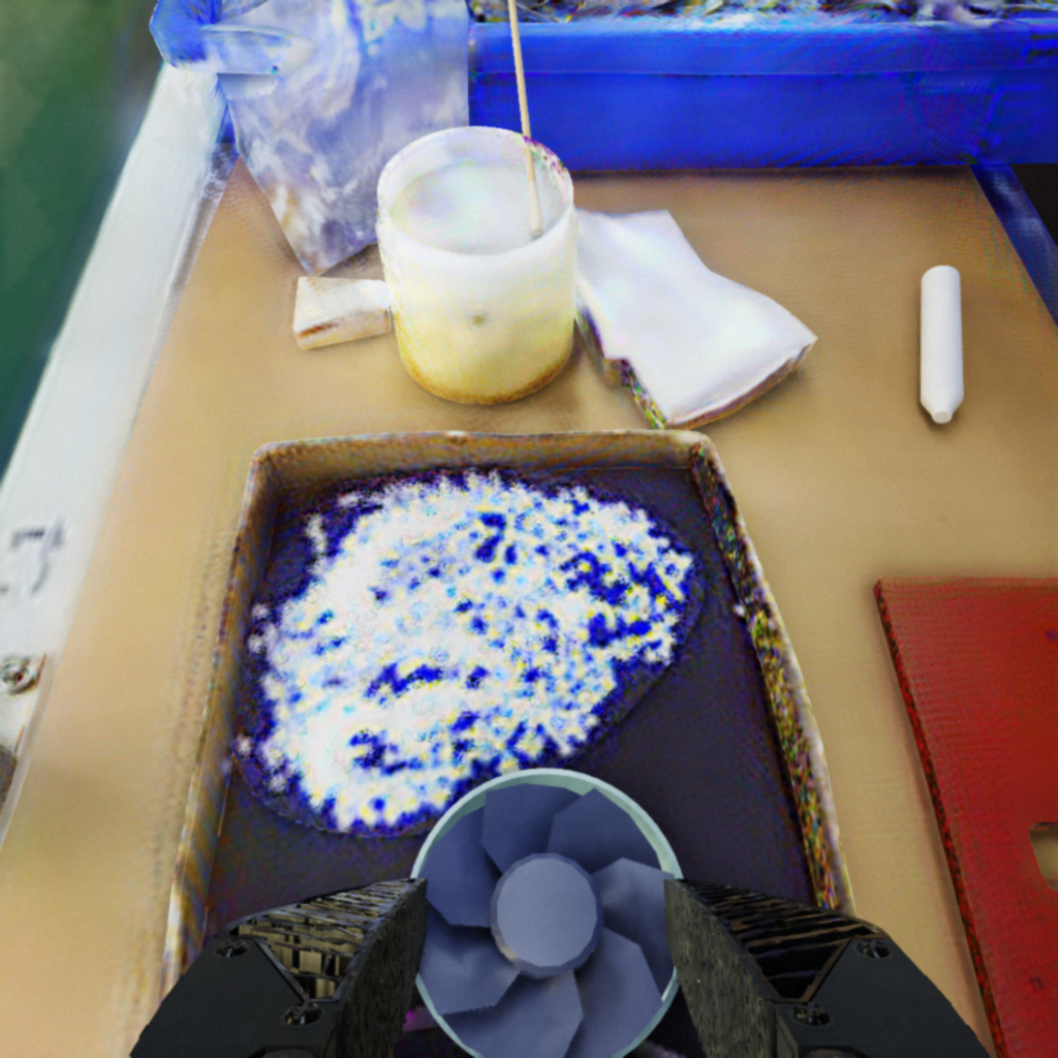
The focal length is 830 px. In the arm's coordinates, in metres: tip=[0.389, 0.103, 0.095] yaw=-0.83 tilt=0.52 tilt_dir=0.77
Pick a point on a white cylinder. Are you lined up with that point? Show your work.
White cylinder: at (934, 397)
Where the gripper would land: (545, 910)
Error right in the picture ≈ 0.148 m
Error up in the picture ≈ 0.180 m
Picture right, in the arm's axes = (cos(yaw), sin(yaw)) = (cos(-0.83), sin(-0.83)) = (0.675, -0.738)
Picture up, in the arm's axes = (-sin(yaw), cos(yaw)) = (0.738, 0.675)
Move = error right · picture right + error up · picture up = 0.148 · (0.675, -0.738) + 0.180 · (0.738, 0.675) = (0.233, 0.012) m
Target = tip + move = (0.389, 0.103) + (0.233, 0.012) = (0.622, 0.115) m
Length of the move = √(0.233² + 0.012²) = 0.233 m
Lined up (within 0.02 m)? 0.233 ≥ 0.02, so no
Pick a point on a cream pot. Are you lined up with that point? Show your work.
Cream pot: at (500, 315)
Where the gripper would land: (545, 910)
Error right in the picture ≈ -0.013 m
Error up in the picture ≈ 0.187 m
Picture right, in the arm's axes = (cos(yaw), sin(yaw)) = (cos(-0.83), sin(-0.83)) = (0.675, -0.738)
Picture up, in the arm's axes = (-sin(yaw), cos(yaw)) = (0.738, 0.675)
Move = error right · picture right + error up · picture up = -0.013 · (0.675, -0.738) + 0.187 · (0.738, 0.675) = (0.129, 0.136) m
Target = tip + move = (0.389, 0.103) + (0.129, 0.136) = (0.518, 0.239) m
Length of the move = √(0.129² + 0.136²) = 0.187 m
Lined up (within 0.02 m)? 0.187 ≥ 0.02, so no
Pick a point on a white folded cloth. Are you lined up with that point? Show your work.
White folded cloth: at (690, 312)
Where the gripper would land: (545, 910)
Error right in the picture ≈ 0.058 m
Error up in the picture ≈ 0.212 m
Picture right, in the arm's axes = (cos(yaw), sin(yaw)) = (cos(-0.83), sin(-0.83)) = (0.675, -0.738)
Picture up, in the arm's axes = (-sin(yaw), cos(yaw)) = (0.738, 0.675)
Move = error right · picture right + error up · picture up = 0.058 · (0.675, -0.738) + 0.212 · (0.738, 0.675) = (0.196, 0.100) m
Target = tip + move = (0.389, 0.103) + (0.196, 0.100) = (0.585, 0.203) m
Length of the move = √(0.196² + 0.100²) = 0.220 m
Lined up (within 0.02 m)? 0.220 ≥ 0.02, so no
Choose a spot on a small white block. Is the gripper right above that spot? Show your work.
Small white block: at (330, 309)
Where the gripper would land: (545, 910)
Error right in the picture ≈ -0.086 m
Error up in the picture ≈ 0.229 m
Picture right, in the arm's axes = (cos(yaw), sin(yaw)) = (cos(-0.83), sin(-0.83)) = (0.675, -0.738)
Picture up, in the arm's axes = (-sin(yaw), cos(yaw)) = (0.738, 0.675)
Move = error right · picture right + error up · picture up = -0.086 · (0.675, -0.738) + 0.229 · (0.738, 0.675) = (0.111, 0.218) m
Target = tip + move = (0.389, 0.103) + (0.111, 0.218) = (0.500, 0.321) m
Length of the move = √(0.111² + 0.218²) = 0.245 m
Lined up (within 0.02 m)? 0.245 ≥ 0.02, so no
